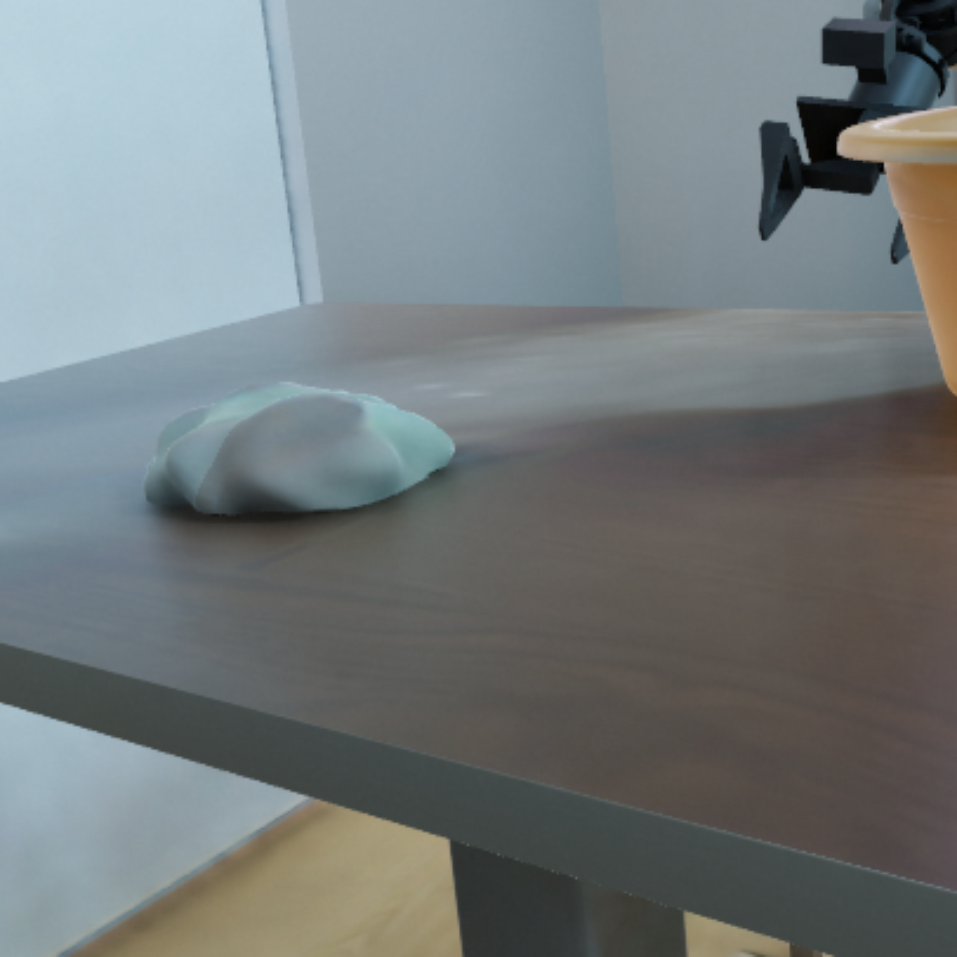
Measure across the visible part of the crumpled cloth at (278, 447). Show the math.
True size ≈ 12.7 cm
Endpoints: (155, 452), (452, 440)
Size in the image = √((452 − 155)² + (452 − 440)²) = 297 px
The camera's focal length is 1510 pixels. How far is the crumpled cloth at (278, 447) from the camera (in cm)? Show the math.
Distance from the camera = focal length × true size ÷ size in the image = 1510 × 12.7 ÷ 297 = 64.6 cm
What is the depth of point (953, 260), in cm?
61.9
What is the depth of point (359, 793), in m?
0.396
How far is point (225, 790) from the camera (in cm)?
185.7
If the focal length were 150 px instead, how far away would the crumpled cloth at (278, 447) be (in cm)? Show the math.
Distance from the camera = focal length × true size ÷ size in the image = 150 × 12.7 ÷ 297 = 6.4 cm
